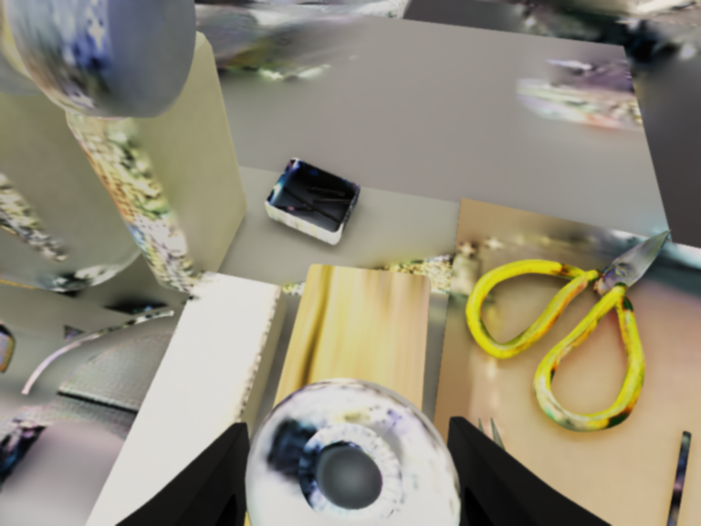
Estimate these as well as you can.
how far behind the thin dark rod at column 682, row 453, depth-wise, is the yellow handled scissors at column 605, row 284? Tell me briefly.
5.5cm more distance.
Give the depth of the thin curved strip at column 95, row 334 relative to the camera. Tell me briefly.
Depth: 25.9cm.
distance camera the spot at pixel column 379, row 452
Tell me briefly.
Close to 7.9cm.
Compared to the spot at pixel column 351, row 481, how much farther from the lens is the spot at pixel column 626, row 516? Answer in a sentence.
Depth difference is 11.9cm.
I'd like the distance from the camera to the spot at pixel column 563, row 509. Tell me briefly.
Close to 6.2cm.
